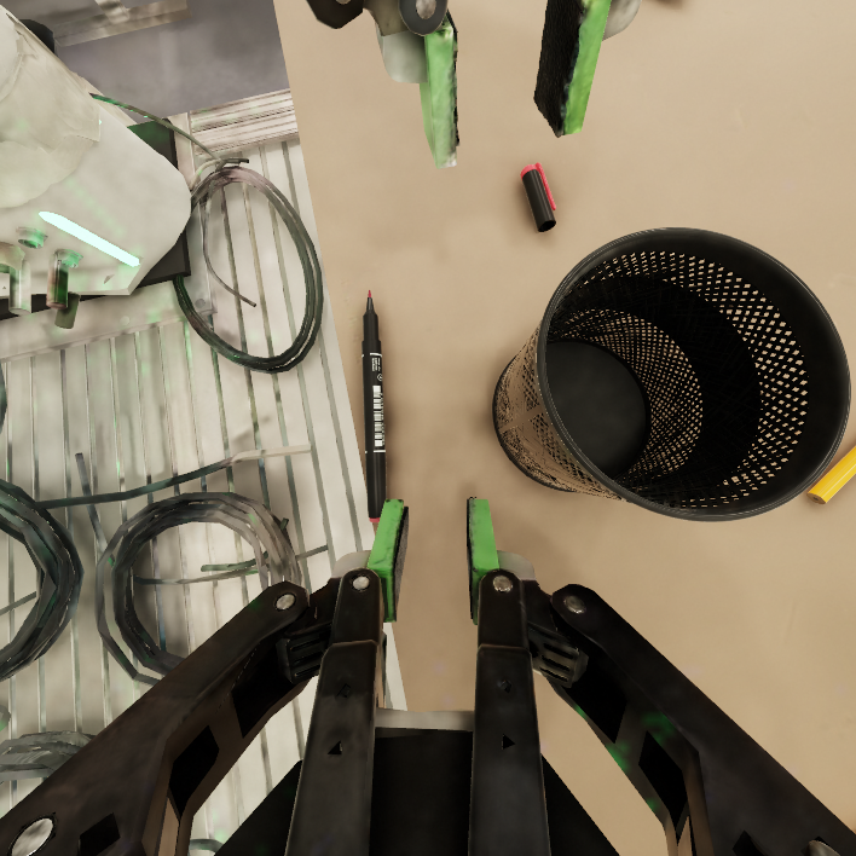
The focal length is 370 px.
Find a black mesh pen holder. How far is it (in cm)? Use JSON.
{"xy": [566, 404], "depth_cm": 19.4}
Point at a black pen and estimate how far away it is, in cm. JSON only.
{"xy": [375, 439], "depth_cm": 18.5}
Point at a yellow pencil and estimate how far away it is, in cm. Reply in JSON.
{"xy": [830, 483], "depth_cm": 17.8}
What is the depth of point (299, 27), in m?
0.250
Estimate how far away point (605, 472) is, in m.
0.187
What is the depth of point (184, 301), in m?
0.355
